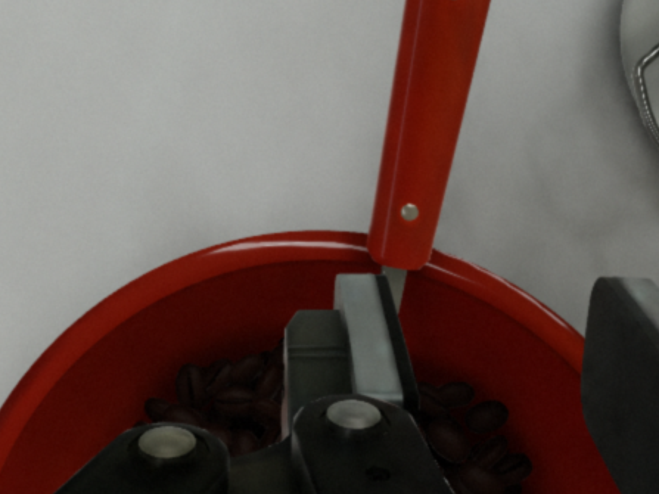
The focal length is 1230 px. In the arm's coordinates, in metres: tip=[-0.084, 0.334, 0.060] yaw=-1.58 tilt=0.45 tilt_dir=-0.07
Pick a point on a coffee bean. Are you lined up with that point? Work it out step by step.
Coffee bean: pixel (482, 479)
Spot straight below the gripper: (370, 335)
Gap right in the picture ≈ 0.029 m
Gap up in the picture ≈ -0.033 m
Picture right, in the arm's axes = (cos(yaw), sin(yaw)) = (cos(-1.58), sin(-1.58)) = (-0.009, -1.000)
Picture up, in the arm's axes = (-sin(yaw), cos(yaw)) = (1.000, -0.009)
Move = gap right × picture right + gap up × picture up = 0.029 × (-0.009, -1.000) + (-0.033) × (1.000, -0.009) = (-0.033, -0.029) m
Goal = tip + move = (-0.084, 0.334) + (-0.033, -0.029) = (-0.117, 0.305) m
Distance to move = √((-0.033)² + (-0.029)²) = 0.044 m
Lined up (within 0.02 m)? 0.044 ≥ 0.02, so no
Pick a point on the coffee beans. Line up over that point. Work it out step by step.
Coffee beans: pixel (507, 463)
Spot straight below the gripper: (370, 335)
Gap right in the picture ≈ 0.036 m
Gap up in the picture ≈ -0.029 m
Picture right, in the arm's axes = (cos(yaw), sin(yaw)) = (cos(-1.58), sin(-1.58)) = (-0.009, -1.000)
Picture up, in the arm's axes = (-sin(yaw), cos(yaw)) = (1.000, -0.009)
Move = gap right × picture right + gap up × picture up = 0.036 × (-0.009, -1.000) + (-0.029) × (1.000, -0.009) = (-0.029, -0.036) m
Goal = tip + move = (-0.084, 0.334) + (-0.029, -0.036) = (-0.113, 0.298) m
Distance to move = √((-0.029)² + (-0.036)²) = 0.046 m
Already lined up (within 0.02 m)? 0.046 ≥ 0.02, so no
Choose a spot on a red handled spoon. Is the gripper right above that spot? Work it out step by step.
Red handled spoon: pixel (447, 14)
Spot straight below the gripper: (370, 335)
Gap right in the picture ≈ 0.010 m
Gap up in the picture ≈ 0.065 m
Picture right, in the arm's axes = (cos(yaw), sin(yaw)) = (cos(-1.58), sin(-1.58)) = (-0.009, -1.000)
Picture up, in the arm's axes = (-sin(yaw), cos(yaw)) = (1.000, -0.009)
Move = gap right × picture right + gap up × picture up = 0.010 × (-0.009, -1.000) + 0.065 × (1.000, -0.009) = (0.065, -0.011) m
Goal = tip + move = (-0.084, 0.334) + (0.065, -0.011) = (-0.019, 0.323) m
Distance to move = √(0.065² + (-0.011)²) = 0.066 m
Lined up (within 0.02 m)? 0.066 ≥ 0.02, so no
